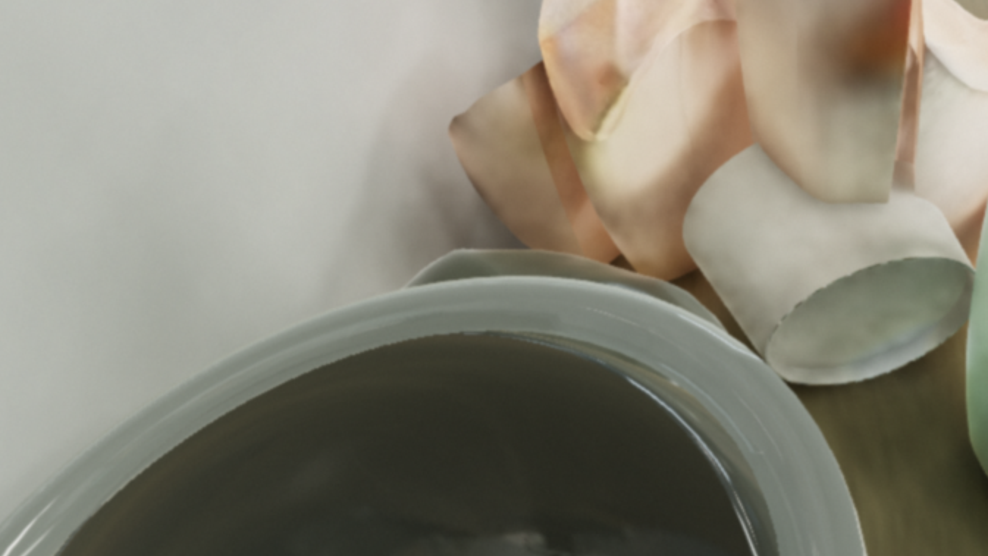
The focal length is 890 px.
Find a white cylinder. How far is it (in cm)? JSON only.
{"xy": [793, 264], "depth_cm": 25.1}
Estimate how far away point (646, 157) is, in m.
0.28
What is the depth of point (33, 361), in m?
0.18
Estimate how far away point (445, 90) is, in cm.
36.4
